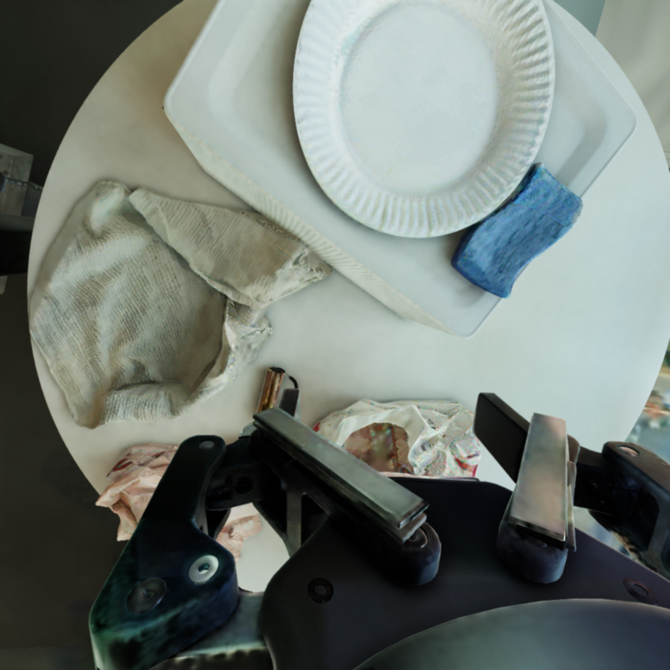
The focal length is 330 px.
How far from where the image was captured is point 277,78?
10.41 inches

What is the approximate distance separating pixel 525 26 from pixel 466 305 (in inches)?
9.17

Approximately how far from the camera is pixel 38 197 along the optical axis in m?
0.995

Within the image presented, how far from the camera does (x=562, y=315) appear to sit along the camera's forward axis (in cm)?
53.5

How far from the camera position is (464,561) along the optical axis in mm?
69

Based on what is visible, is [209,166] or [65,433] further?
[65,433]

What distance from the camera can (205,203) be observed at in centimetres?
41.8

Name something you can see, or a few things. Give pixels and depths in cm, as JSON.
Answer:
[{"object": "crumpled grey towel", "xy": [123, 310], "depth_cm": 42.8}, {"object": "small bronze torch", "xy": [268, 390], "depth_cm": 46.8}, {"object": "blue kitchen sponge", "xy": [491, 252], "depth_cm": 31.0}]

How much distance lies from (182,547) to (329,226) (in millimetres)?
269

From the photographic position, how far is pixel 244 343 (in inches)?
17.11

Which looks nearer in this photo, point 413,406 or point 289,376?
point 413,406

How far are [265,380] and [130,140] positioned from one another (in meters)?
0.341

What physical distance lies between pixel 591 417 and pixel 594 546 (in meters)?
0.674

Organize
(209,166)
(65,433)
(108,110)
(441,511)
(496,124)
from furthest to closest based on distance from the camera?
(65,433)
(108,110)
(209,166)
(496,124)
(441,511)

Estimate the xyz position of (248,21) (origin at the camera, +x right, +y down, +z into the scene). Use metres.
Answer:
(-0.066, -0.239, 0.249)

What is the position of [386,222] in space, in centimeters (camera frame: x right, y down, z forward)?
(4.6, -10.1, 29.2)

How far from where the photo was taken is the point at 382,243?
30.7 cm

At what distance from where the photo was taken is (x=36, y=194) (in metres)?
0.993
